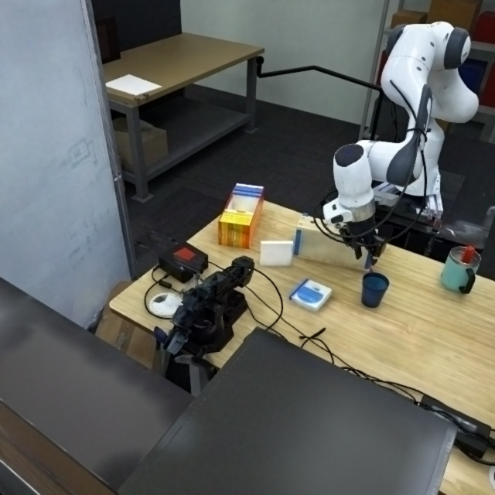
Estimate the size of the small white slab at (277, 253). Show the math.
Real size ~ 10.2 cm
Edge pixels: (259, 253), (292, 253)
Apparent size = 292 - 259 = 33 px
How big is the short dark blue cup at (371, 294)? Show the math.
Real size ~ 10.4 cm
Edge pixels: (367, 307), (378, 273)
Apparent size = sqrt((378 - 367)**2 + (307 - 273)**2) = 36 px
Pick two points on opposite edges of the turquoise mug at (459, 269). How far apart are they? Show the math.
Real size ~ 9.4 cm
Edge pixels: (445, 263), (474, 275)
Apparent size = sqrt((474 - 445)**2 + (275 - 263)**2) = 31 px
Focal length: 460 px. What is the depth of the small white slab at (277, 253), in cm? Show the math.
Depth = focal length * real size / apparent size = 460 * 10.2 / 33 = 142.2 cm
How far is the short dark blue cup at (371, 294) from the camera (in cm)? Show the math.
Depth = focal length * real size / apparent size = 460 * 10.4 / 36 = 132.9 cm
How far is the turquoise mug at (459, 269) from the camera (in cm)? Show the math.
Depth = focal length * real size / apparent size = 460 * 9.4 / 31 = 139.5 cm
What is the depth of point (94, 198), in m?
1.834
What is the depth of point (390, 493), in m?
0.514
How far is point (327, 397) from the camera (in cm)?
60.8
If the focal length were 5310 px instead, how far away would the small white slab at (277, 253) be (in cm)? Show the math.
Depth = focal length * real size / apparent size = 5310 * 10.2 / 33 = 1641.3 cm
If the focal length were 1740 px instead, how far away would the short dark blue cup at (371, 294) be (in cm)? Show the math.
Depth = focal length * real size / apparent size = 1740 * 10.4 / 36 = 502.7 cm
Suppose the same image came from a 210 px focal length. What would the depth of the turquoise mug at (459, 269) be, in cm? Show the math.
Depth = focal length * real size / apparent size = 210 * 9.4 / 31 = 63.7 cm
